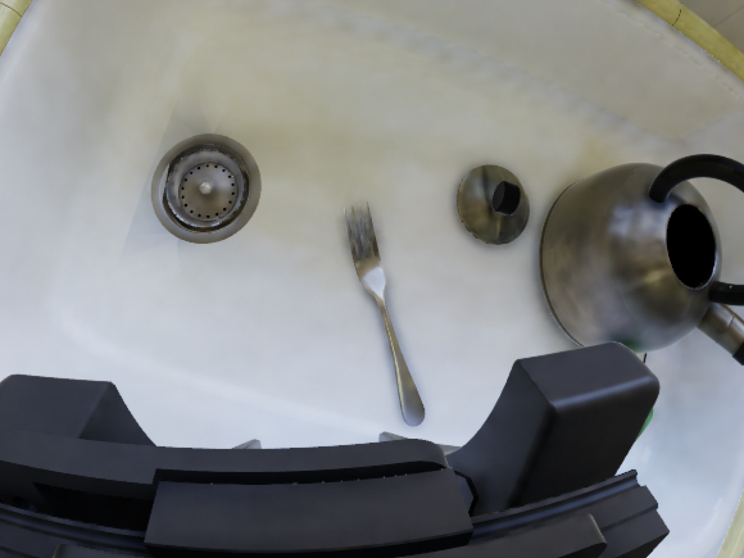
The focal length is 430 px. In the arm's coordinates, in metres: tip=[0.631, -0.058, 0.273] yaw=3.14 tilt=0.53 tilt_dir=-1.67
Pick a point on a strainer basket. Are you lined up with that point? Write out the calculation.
Strainer basket: at (212, 178)
Going straight down, the gripper lands at: (302, 362)
Gap right in the picture ≈ -0.076 m
Gap up in the picture ≈ 0.174 m
Picture right, in the arm's axes = (cos(yaw), sin(yaw)) = (cos(3.14), sin(3.14)) = (-1.000, 0.002)
Picture up, in the arm's axes = (-sin(yaw), cos(yaw)) = (-0.002, -1.000)
Move = gap right × picture right + gap up × picture up = -0.076 × (-1.000, 0.002) + 0.174 × (-0.002, -1.000) = (0.076, -0.174) m
Target = tip + move = (0.631, -0.058) + (0.076, -0.174) = (0.707, -0.232) m
Distance to move = √(0.076² + (-0.174)²) = 0.190 m
Lined up (within 0.02 m)? 0.190 ≥ 0.02, so no
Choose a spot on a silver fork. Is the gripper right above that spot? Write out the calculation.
Silver fork: at (409, 411)
Going straight down, the gripper lands at: (302, 362)
Gap right in the picture ≈ 0.093 m
Gap up in the picture ≈ -0.053 m
Picture right, in the arm's axes = (cos(yaw), sin(yaw)) = (cos(3.14), sin(3.14)) = (-1.000, 0.002)
Picture up, in the arm's axes = (-sin(yaw), cos(yaw)) = (-0.002, -1.000)
Move = gap right × picture right + gap up × picture up = 0.093 × (-1.000, 0.002) + (-0.053) × (-0.002, -1.000) = (-0.093, 0.053) m
Target = tip + move = (0.631, -0.058) + (-0.093, 0.053) = (0.538, -0.005) m
Distance to move = √((-0.093)² + 0.053²) = 0.107 m
Lined up (within 0.02 m)? 0.107 ≥ 0.02, so no
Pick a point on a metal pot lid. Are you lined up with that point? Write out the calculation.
Metal pot lid: at (500, 219)
Going straight down, the gripper lands at: (302, 362)
Gap right in the picture ≈ 0.193 m
Gap up in the picture ≈ 0.115 m
Picture right, in the arm's axes = (cos(yaw), sin(yaw)) = (cos(3.14), sin(3.14)) = (-1.000, 0.002)
Picture up, in the arm's axes = (-sin(yaw), cos(yaw)) = (-0.002, -1.000)
Move = gap right × picture right + gap up × picture up = 0.193 × (-1.000, 0.002) + 0.115 × (-0.002, -1.000) = (-0.193, -0.115) m
Target = tip + move = (0.631, -0.058) + (-0.193, -0.115) = (0.438, -0.173) m
Distance to move = √((-0.193)² + (-0.115)²) = 0.225 m
Lined up (within 0.02 m)? 0.225 ≥ 0.02, so no
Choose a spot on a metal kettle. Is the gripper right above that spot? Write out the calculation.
Metal kettle: at (647, 262)
Going straight down, the gripper lands at: (302, 362)
Gap right in the picture ≈ 0.270 m
Gap up in the picture ≈ 0.059 m
Picture right, in the arm's axes = (cos(yaw), sin(yaw)) = (cos(3.14), sin(3.14)) = (-1.000, 0.002)
Picture up, in the arm's axes = (-sin(yaw), cos(yaw)) = (-0.002, -1.000)
Move = gap right × picture right + gap up × picture up = 0.270 × (-1.000, 0.002) + 0.059 × (-0.002, -1.000) = (-0.270, -0.058) m
Target = tip + move = (0.631, -0.058) + (-0.270, -0.058) = (0.361, -0.116) m
Distance to move = √((-0.270)² + (-0.058)²) = 0.276 m
Lined up (within 0.02 m)? 0.276 ≥ 0.02, so no
